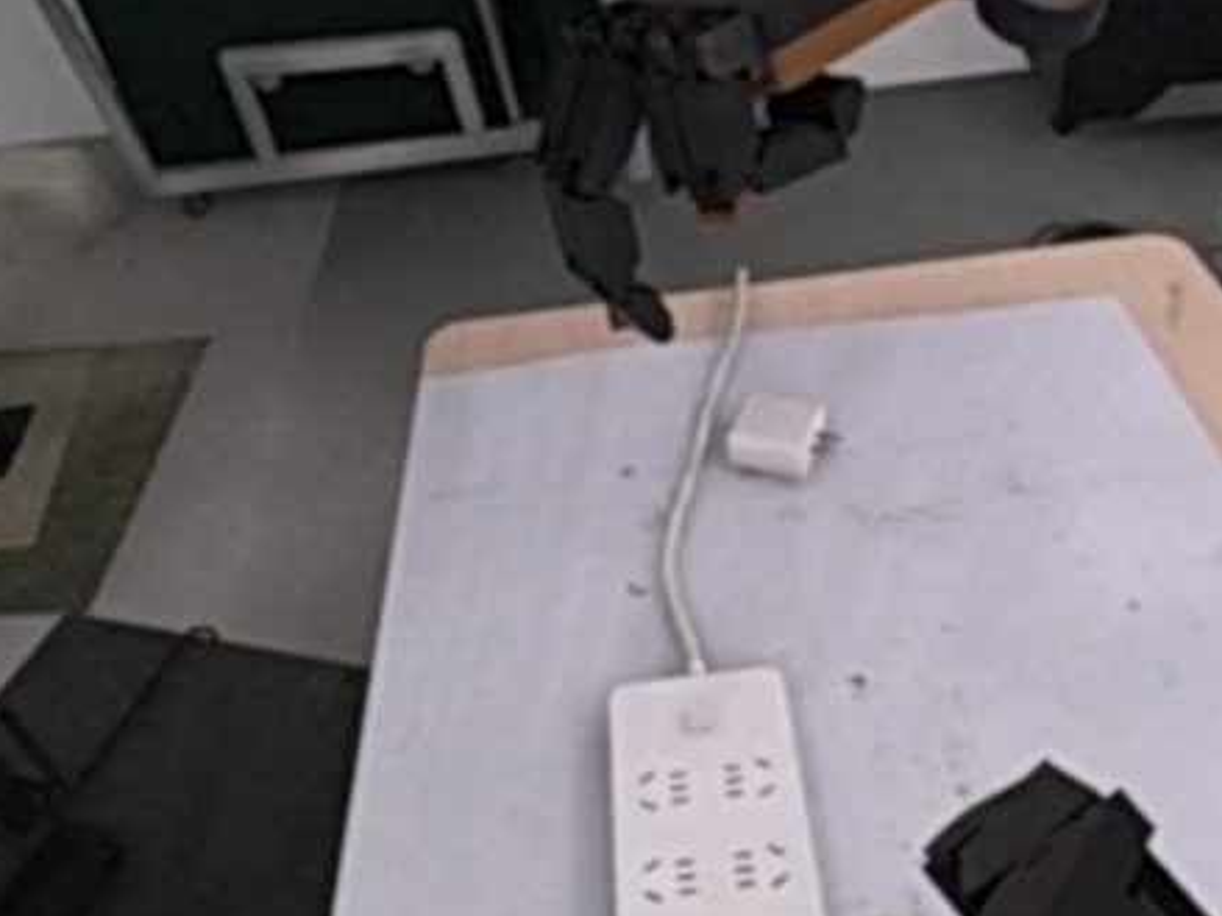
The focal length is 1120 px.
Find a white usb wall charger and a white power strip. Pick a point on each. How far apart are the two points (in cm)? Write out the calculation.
White usb wall charger: at (772, 444), depth: about 68.0 cm
White power strip: at (705, 780), depth: about 51.0 cm
Offset across the image: about 15.2 cm
Depth offset = 68.0 - 51.0 = 17.0 cm
Distance = sqrt(offset across the image^2 + depth offset^2) = sqrt(15.2^2 + 17.0^2) = 22.8 cm
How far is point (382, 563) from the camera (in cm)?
157.0
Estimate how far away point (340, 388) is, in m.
1.882
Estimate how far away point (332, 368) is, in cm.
192.5
